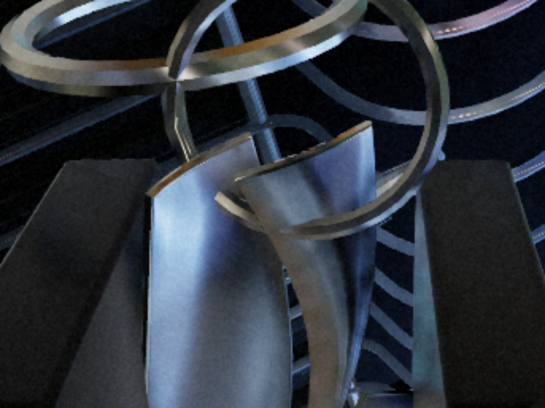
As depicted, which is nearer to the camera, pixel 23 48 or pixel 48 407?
pixel 48 407

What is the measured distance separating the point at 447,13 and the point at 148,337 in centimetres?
28.6

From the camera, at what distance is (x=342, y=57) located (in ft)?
1.167

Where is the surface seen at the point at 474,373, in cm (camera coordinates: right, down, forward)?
(1.1, 0.9, 6.4)

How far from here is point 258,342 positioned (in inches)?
3.71

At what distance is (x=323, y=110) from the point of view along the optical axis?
0.366 metres

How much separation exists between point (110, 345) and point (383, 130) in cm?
30.9

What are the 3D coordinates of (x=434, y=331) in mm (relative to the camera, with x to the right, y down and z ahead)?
(9, 7, 71)

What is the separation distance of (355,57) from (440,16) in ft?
0.093

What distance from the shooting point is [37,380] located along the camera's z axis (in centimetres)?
6.5

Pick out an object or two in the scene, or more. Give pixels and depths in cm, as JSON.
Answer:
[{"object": "shiny metal utensil", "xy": [193, 273], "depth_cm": 8.7}]

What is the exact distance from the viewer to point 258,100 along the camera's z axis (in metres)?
0.306

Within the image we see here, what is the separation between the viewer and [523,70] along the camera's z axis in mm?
385

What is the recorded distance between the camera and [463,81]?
379 mm

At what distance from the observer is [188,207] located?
8.3cm

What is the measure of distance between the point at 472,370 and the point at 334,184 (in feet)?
0.077

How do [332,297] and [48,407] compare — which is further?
[332,297]

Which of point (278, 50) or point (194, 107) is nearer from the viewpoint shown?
point (278, 50)
